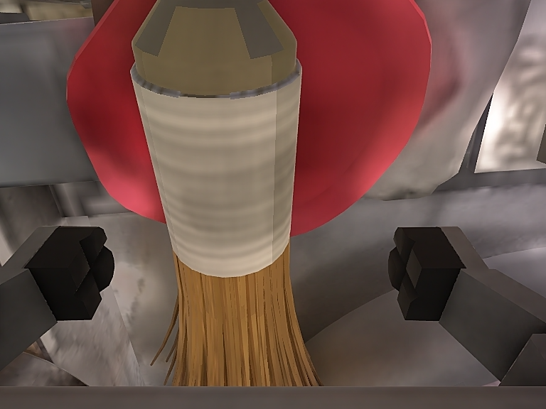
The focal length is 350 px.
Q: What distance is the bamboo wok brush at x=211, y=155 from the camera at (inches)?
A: ~3.8 in
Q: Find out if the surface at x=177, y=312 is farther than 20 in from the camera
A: no
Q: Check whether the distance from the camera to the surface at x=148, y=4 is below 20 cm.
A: yes
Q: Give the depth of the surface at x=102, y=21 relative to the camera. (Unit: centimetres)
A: ~11.1 cm
